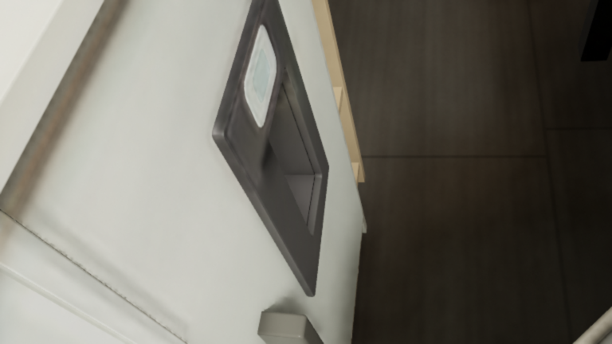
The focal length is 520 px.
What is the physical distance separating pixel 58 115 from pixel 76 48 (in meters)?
0.02

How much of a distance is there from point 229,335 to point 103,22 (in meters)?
0.15

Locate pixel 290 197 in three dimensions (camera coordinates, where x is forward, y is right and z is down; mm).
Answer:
(311, -9, 15)

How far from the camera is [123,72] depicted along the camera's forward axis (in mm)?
158

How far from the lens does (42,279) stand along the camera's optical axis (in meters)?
0.12

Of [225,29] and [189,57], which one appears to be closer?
[189,57]

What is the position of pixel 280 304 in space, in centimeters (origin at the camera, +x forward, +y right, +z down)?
(31.3, -1.6, 8.1)

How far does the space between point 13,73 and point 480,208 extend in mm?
640

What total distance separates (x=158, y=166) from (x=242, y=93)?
0.232 feet

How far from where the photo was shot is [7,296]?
11.8 centimetres

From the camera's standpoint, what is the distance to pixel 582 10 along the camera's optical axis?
82.8 cm

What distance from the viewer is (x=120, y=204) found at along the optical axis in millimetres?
157

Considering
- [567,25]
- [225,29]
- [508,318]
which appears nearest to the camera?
[225,29]

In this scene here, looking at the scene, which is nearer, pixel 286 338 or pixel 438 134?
pixel 286 338

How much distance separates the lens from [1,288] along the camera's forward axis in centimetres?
11.6

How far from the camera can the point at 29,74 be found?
110 millimetres

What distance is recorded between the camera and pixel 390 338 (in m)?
0.61

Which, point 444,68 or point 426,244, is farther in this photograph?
point 444,68

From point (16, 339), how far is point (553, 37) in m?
0.86

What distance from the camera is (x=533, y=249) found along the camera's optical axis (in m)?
0.63

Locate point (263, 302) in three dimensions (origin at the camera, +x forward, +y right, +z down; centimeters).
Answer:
(28.4, -2.3, 7.2)

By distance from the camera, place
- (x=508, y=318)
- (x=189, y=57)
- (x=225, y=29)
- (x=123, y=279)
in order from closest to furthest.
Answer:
(x=123, y=279)
(x=189, y=57)
(x=225, y=29)
(x=508, y=318)

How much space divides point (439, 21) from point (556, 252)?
447 millimetres
